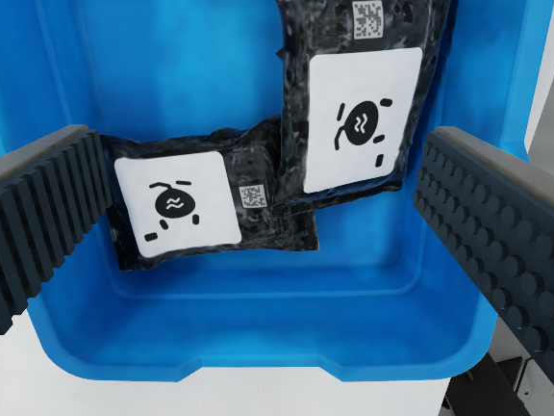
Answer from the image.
[request] So how much further back is the spot at column 551, row 127 than the spot at column 384, row 310, then? Use a full sentence.
[reply] The camera's distance to the spot at column 551, row 127 is greater than its distance to the spot at column 384, row 310 by 741mm.
[request] how much further back is the spot at column 122, row 411 compared to the spot at column 23, row 121
Use a full sentence.
[reply] Relative to the camera, the spot at column 122, row 411 is deeper than the spot at column 23, row 121 by 159mm.
[request] Determine whether the black packet seen at column 327, row 109 is positioned at a distance of less than 130mm from the camera.
[reply] Nope
[request] Please report the distance between the lens and the spot at column 314, row 398. Use a full sentence.
[reply] The spot at column 314, row 398 sits 322mm from the camera.
[request] How far does the camera sit from the spot at column 494, row 221? Use a full sentence.
[reply] The camera sees the spot at column 494, row 221 at a depth of 63mm.
[request] How far is the spot at column 551, row 127 from the black packet seen at column 327, row 109? Use a full sentence.
[reply] Taking depth into account, the spot at column 551, row 127 and the black packet seen at column 327, row 109 are 1047mm apart.
[request] Depth reading at the spot at column 310, row 307? Use a full sentence.
[reply] The distance between the lens and the spot at column 310, row 307 is 237mm.
[request] how far away is the spot at column 122, row 411 from the spot at column 494, row 221
Use a full sentence.
[reply] From the spot at column 494, row 221 to the spot at column 122, row 411 it is 370mm.
